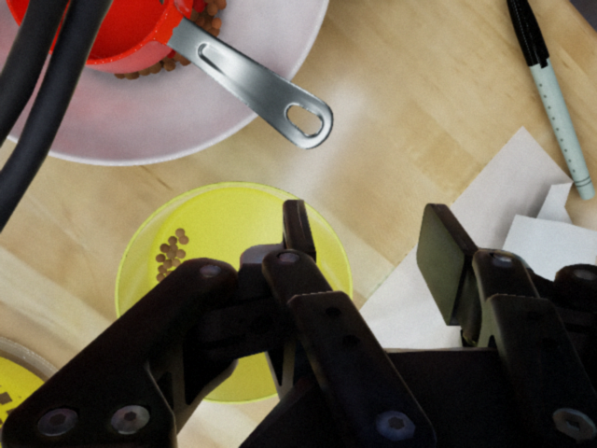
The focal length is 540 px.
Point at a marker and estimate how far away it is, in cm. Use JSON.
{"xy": [570, 146], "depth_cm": 31.4}
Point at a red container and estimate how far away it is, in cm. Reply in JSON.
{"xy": [136, 35], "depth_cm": 24.8}
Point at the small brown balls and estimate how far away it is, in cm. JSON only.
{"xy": [170, 254], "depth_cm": 30.2}
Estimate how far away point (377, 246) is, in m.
0.323
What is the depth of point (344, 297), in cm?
10.3
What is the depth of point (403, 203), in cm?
31.8
